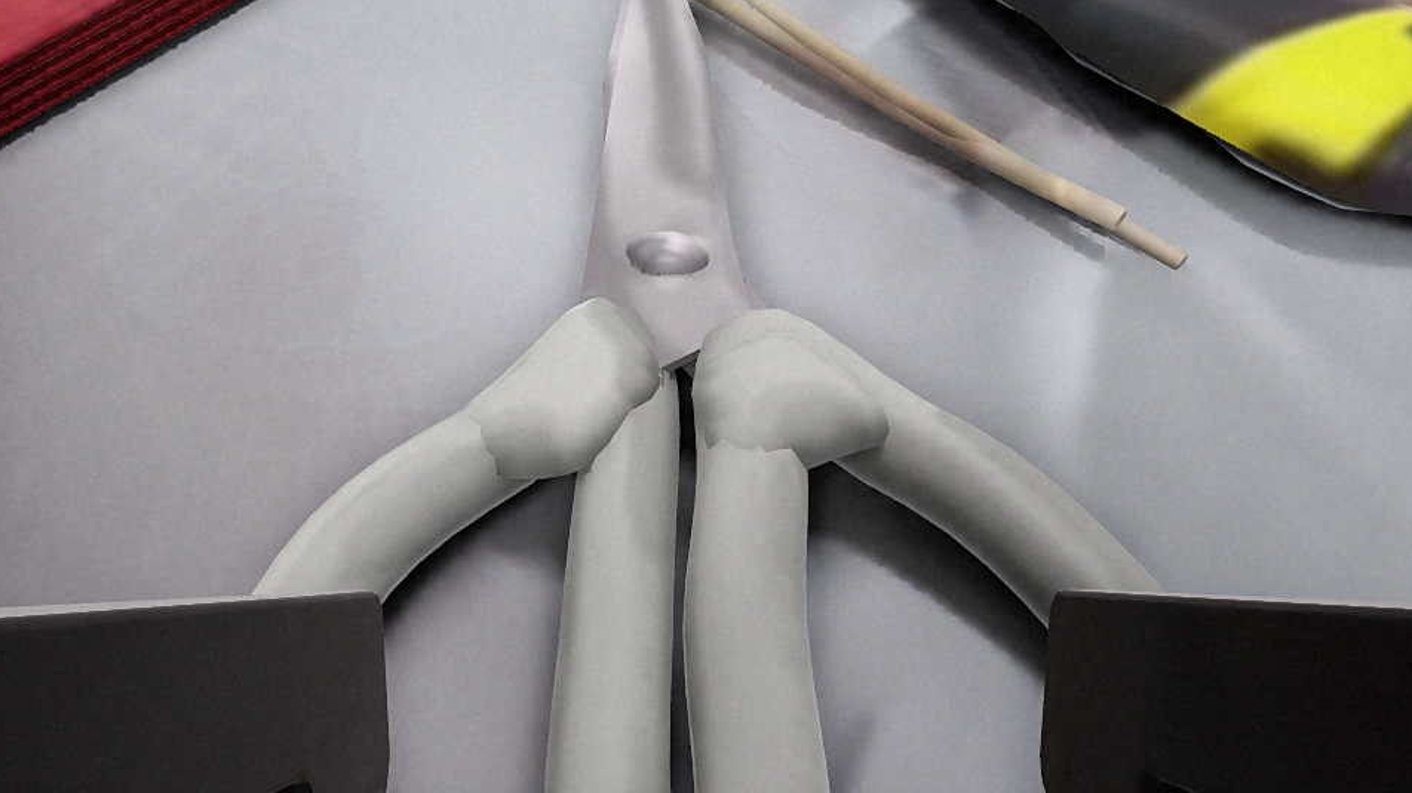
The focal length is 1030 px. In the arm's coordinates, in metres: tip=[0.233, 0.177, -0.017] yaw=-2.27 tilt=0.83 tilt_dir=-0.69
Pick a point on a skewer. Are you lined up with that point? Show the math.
Skewer: pixel (948, 125)
Going straight down, the gripper lands at: (710, 746)
Gap right in the image ≈ 0.036 m
Gap up in the image ≈ 0.089 m
Image right, in the arm's axes = (cos(yaw), sin(yaw)) = (cos(-2.27), sin(-2.27)) = (-0.644, -0.765)
Image up, in the arm's axes = (-sin(yaw), cos(yaw)) = (0.765, -0.644)
Move = gap right × image right + gap up × image up = 0.036 × (-0.644, -0.765) + 0.089 × (0.765, -0.644) = (0.045, -0.085) m
New position = tip + move = (0.233, 0.177) + (0.045, -0.085) = (0.278, 0.092) m
Length of the move = √(0.045² + (-0.085)²) = 0.096 m
Lined up (within 0.02 m)? 0.096 ≥ 0.02, so no
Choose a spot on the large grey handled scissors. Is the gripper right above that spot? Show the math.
Large grey handled scissors: pixel (685, 276)
Going straight down, the gripper lands at: (710, 746)
Gap right in the image ≈ -0.002 m
Gap up in the image ≈ 0.055 m
Image right, in the arm's axes = (cos(yaw), sin(yaw)) = (cos(-2.27), sin(-2.27)) = (-0.644, -0.765)
Image up, in the arm's axes = (-sin(yaw), cos(yaw)) = (0.765, -0.644)
Move = gap right × image right + gap up × image up = -0.002 × (-0.644, -0.765) + 0.055 × (0.765, -0.644) = (0.043, -0.034) m
New position = tip + move = (0.233, 0.177) + (0.043, -0.034) = (0.276, 0.143) m
Length of the move = √(0.043² + (-0.034)²) = 0.055 m
Lined up (within 0.02 m)? 0.055 ≥ 0.02, so no
